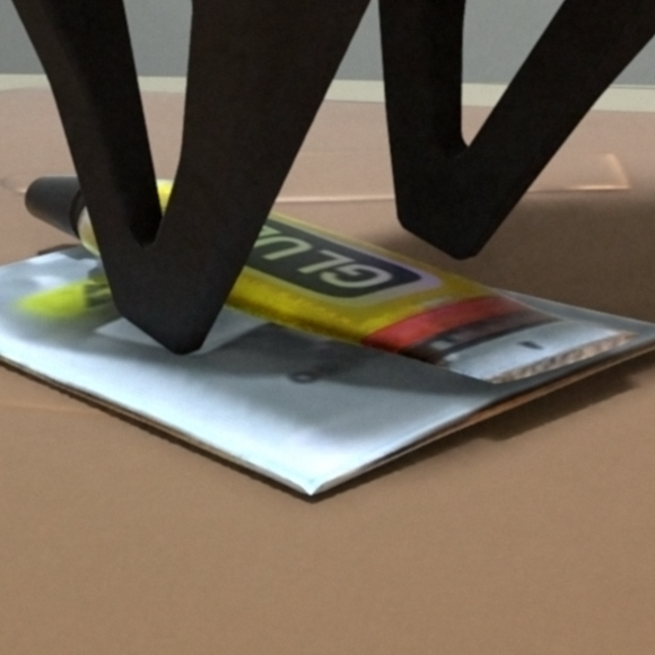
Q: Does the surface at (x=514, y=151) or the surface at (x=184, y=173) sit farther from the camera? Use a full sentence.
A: Between the surface at (x=514, y=151) and the surface at (x=184, y=173), the one lying at greater depth is the surface at (x=514, y=151).
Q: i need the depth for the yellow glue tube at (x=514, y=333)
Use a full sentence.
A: The yellow glue tube at (x=514, y=333) appears at a camera distance of 9.1 in.
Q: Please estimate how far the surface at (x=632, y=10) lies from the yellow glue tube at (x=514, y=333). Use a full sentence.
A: Taking depth into account, the surface at (x=632, y=10) and the yellow glue tube at (x=514, y=333) are 1.9 in apart.
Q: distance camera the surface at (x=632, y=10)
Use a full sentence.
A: The surface at (x=632, y=10) lies at roughly 9.6 in from the camera.
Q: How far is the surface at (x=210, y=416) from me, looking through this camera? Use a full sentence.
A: The surface at (x=210, y=416) sits 8.8 in from the camera.
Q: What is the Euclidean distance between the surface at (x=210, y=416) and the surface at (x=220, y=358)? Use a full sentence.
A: As the crow flies, the surface at (x=210, y=416) to the surface at (x=220, y=358) is 0.7 in.
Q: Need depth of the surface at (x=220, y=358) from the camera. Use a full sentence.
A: Relative to the camera, the surface at (x=220, y=358) sits at a depth of 9.5 in.
